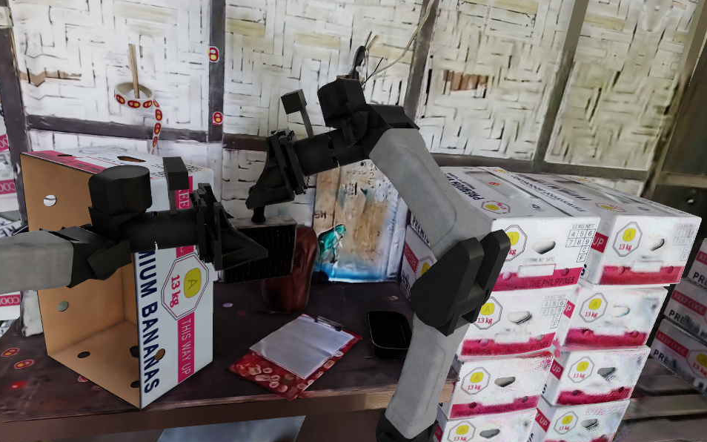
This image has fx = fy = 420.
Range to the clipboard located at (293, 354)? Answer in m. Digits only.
1.2

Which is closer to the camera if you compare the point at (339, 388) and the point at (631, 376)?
point at (339, 388)

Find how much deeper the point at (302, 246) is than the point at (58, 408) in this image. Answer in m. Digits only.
0.5

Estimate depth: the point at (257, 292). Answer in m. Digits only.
1.5

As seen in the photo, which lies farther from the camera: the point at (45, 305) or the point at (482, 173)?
point at (482, 173)

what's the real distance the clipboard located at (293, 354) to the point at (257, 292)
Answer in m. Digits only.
0.4

